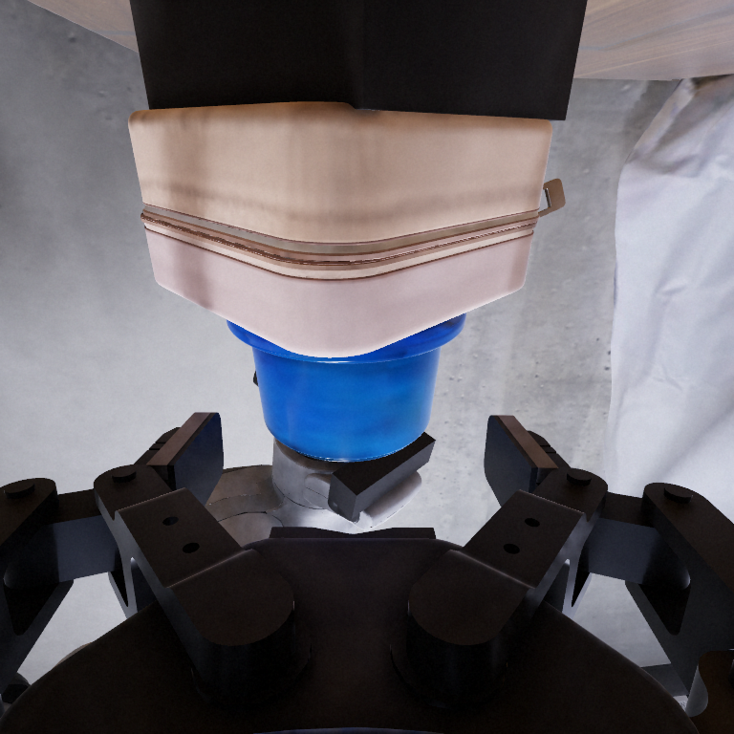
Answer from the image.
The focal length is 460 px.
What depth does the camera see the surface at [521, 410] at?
about 36.6 inches
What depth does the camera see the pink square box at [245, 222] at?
about 4.0 inches
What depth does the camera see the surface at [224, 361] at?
about 31.7 inches
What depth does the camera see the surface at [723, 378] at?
about 25.8 inches
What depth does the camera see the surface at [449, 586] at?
about 2.4 inches
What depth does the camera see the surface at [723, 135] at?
about 23.5 inches
